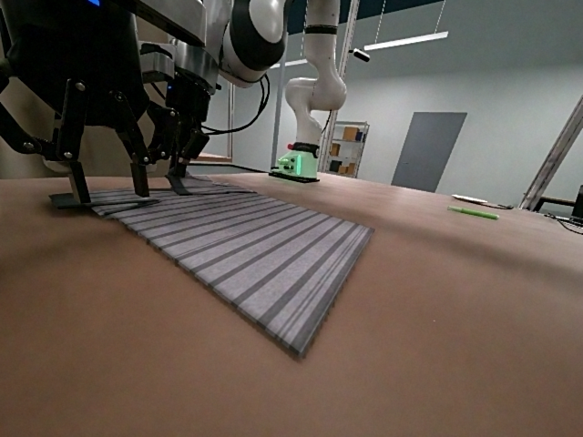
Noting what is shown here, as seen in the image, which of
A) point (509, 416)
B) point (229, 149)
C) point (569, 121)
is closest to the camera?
point (509, 416)

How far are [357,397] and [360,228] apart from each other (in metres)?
0.25

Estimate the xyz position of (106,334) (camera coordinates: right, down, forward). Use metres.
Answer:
(-0.108, 0.068, 0.103)

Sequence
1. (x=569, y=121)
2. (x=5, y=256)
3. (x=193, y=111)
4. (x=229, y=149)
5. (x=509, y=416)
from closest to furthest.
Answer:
(x=509, y=416)
(x=5, y=256)
(x=193, y=111)
(x=569, y=121)
(x=229, y=149)

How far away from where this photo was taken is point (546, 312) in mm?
174

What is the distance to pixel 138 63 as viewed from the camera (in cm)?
16.5

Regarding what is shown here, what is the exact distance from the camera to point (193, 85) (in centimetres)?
33.4

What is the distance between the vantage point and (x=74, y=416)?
0.239 ft

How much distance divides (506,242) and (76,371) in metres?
0.61

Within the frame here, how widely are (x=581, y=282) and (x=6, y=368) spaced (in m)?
0.56

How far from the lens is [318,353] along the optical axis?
10.9 cm

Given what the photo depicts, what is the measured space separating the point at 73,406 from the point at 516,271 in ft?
1.45

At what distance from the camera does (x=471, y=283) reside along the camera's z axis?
0.673 ft

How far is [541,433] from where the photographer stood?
0.287ft

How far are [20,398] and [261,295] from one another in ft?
0.37

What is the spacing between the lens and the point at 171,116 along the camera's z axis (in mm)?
208

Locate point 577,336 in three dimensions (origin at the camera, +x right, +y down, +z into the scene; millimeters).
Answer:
(241, 100, 150)

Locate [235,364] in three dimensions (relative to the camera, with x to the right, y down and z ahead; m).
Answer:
(-0.031, 0.080, 0.098)

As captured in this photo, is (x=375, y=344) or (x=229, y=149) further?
(x=229, y=149)

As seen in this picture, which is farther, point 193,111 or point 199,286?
point 193,111

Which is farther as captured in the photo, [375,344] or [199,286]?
[199,286]

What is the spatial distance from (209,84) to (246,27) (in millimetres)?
116

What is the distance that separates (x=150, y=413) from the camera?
76 millimetres
